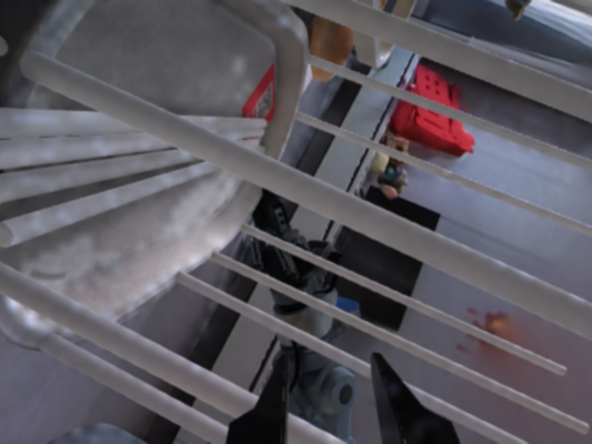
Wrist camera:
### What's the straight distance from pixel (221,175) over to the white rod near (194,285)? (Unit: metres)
0.135 m

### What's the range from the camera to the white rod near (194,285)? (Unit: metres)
0.396 m

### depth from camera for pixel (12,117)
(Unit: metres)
0.152 m

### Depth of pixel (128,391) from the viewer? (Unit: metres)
0.237 m

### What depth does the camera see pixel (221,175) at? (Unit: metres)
0.486 m

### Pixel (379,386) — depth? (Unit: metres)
0.122 m

